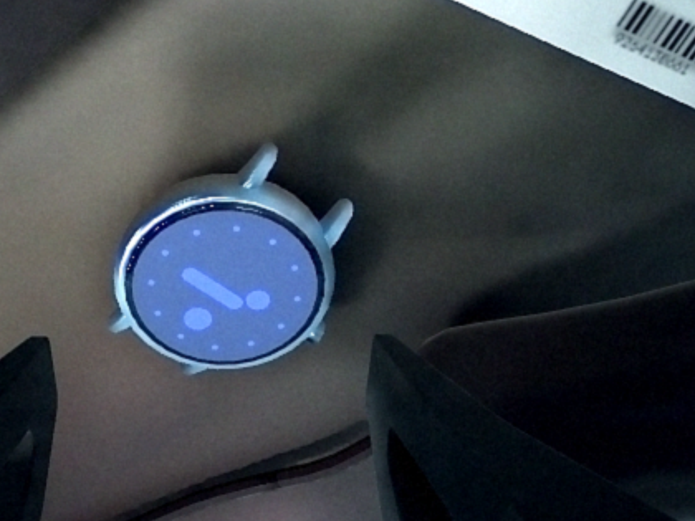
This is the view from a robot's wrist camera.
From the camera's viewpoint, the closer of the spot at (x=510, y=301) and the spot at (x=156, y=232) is the spot at (x=156, y=232).
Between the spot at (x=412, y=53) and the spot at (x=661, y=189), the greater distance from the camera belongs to the spot at (x=661, y=189).
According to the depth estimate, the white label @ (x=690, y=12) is 12.5 cm from the camera.
